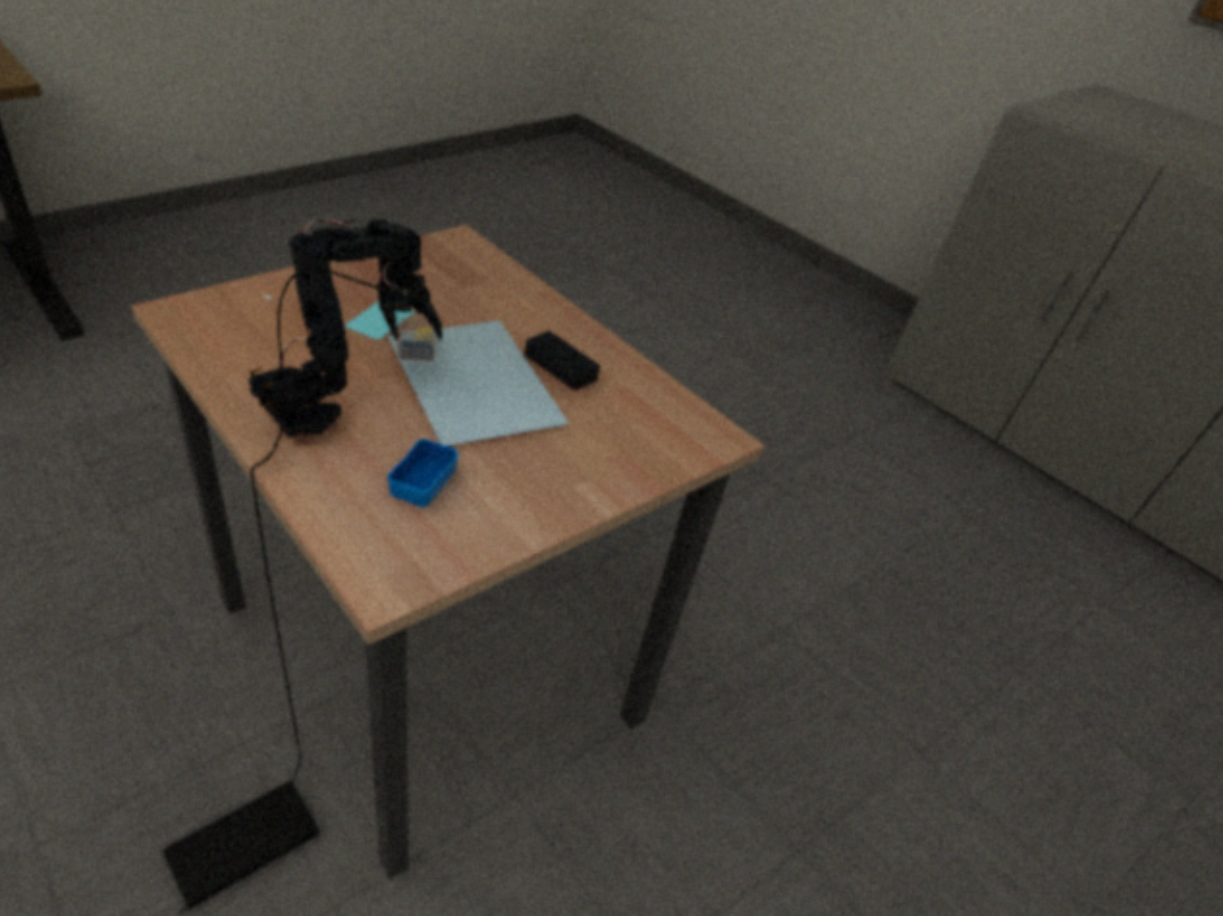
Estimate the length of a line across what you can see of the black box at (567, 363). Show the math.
Physical span ≈ 12.8 cm
Endpoints: (530, 337), (593, 382)
Apparent span = sqrt((593 - 530)^2 + (382 - 337)^2) = 77 px
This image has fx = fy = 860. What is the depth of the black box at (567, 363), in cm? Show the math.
Distance = focal length * physical span / apparent span = 860 * 12.8 / 77 = 143.0 cm
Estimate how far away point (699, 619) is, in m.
2.005
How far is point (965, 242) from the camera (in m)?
2.371
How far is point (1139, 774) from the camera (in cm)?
179.1
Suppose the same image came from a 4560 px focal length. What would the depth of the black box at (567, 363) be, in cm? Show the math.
Distance = focal length * physical span / apparent span = 4560 * 12.8 / 77 = 758.0 cm
